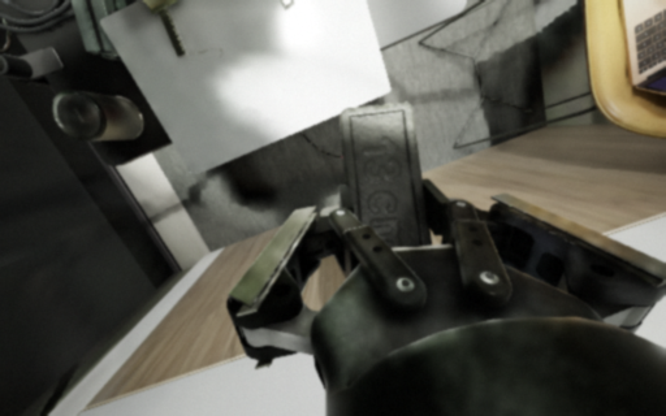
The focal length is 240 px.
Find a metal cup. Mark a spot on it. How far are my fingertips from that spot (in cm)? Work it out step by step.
Where the fingertips would meet: pixel (382, 193), depth ≈ 17.1 cm
Metal cup: pixel (77, 120), depth ≈ 30.6 cm
Forward = object depth − fingertip depth = 30.6 − 17.1 = 13.5 cm
Right of the fingertips ≈ -35.5 cm
Down from the fingertips ≈ -10.0 cm
Straight-line distance = √(forward² + right² + down²) = √(13.5² + (-35.5)² + (-10.0)²) = 39.3 cm
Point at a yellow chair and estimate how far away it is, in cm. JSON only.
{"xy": [648, 112], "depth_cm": 53.5}
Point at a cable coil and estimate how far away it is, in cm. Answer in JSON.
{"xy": [55, 16], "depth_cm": 32.1}
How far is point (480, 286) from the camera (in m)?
0.07
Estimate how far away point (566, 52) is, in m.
1.07
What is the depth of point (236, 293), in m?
0.08
